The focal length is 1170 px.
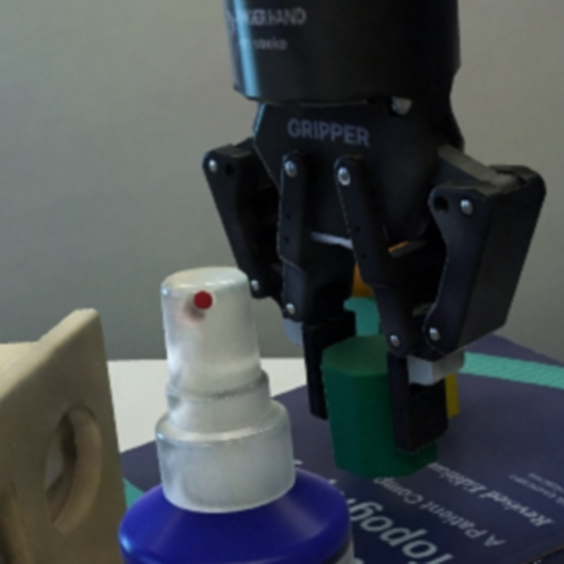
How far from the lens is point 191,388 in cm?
23.1

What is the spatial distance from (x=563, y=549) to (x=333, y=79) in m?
0.188

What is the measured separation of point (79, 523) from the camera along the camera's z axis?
372mm

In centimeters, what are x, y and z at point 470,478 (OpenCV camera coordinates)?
(7.5, 7.8, 46.3)

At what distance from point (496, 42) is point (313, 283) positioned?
190.6 cm

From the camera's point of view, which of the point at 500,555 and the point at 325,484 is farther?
the point at 500,555

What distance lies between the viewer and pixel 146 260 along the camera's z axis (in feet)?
7.728

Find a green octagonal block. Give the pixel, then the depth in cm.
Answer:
(376,454), 41.4 cm

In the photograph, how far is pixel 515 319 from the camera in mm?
2362

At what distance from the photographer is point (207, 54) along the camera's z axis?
225.0 centimetres

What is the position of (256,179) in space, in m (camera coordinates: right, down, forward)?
(-0.009, -0.038, 0.431)

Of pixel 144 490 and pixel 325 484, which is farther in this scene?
pixel 144 490

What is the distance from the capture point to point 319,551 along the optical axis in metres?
0.231

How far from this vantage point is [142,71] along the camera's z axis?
226.2 cm

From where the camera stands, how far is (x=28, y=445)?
1.094ft

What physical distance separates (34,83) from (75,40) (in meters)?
0.118

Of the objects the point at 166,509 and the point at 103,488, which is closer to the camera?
the point at 166,509

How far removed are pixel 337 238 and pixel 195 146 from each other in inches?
75.66
